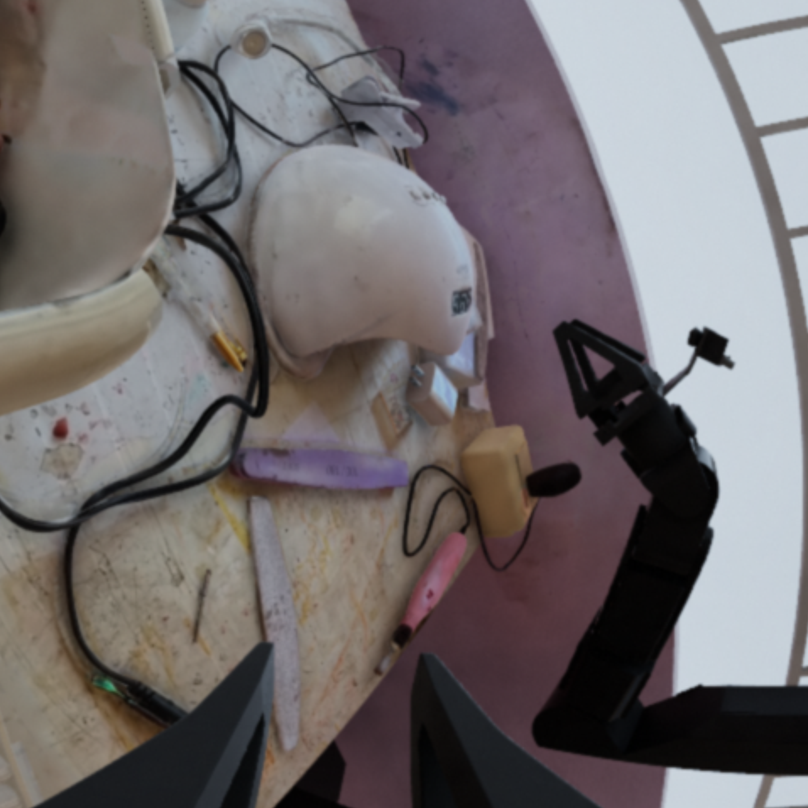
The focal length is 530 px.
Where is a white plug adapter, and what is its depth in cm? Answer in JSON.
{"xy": [423, 398], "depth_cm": 44.1}
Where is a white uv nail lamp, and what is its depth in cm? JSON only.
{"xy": [362, 262], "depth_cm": 31.1}
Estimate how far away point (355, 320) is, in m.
0.320
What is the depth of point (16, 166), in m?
0.173
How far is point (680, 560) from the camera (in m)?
0.383
